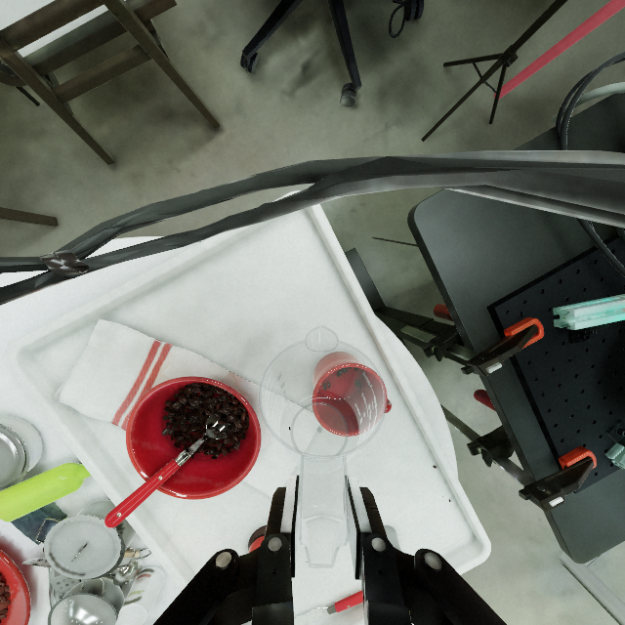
The distance from the camera to the office chair at column 352, row 93 is 96.2 centimetres.
Comparing how far the clear measuring cup at column 313, row 423 and the green bottle at column 53, row 486 are from the camera, the nearer is the clear measuring cup.
The red plate at column 23, row 605 lies at roughly 37.2 centimetres from the camera.
Point column 460, row 149 appears at a camera distance of 107.3 centimetres.
